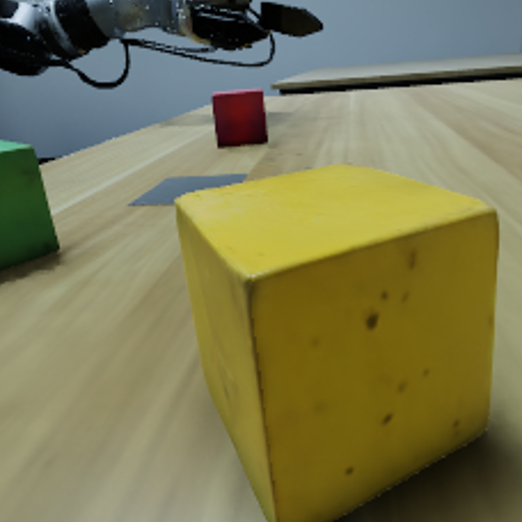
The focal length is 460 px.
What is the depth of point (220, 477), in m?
0.07
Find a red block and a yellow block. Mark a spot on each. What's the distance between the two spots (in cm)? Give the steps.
Red block: at (243, 127), depth ≈ 35.0 cm
Yellow block: at (305, 323), depth ≈ 5.3 cm
Gap across the image ≈ 8.8 cm
Depth gap = 35.0 − 5.3 = 29.7 cm
Total distance = √(gap across the image² + depth gap²) = √(8.8² + 29.7²) = 31.0 cm
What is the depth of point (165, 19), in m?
0.51
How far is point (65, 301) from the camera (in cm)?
13.3
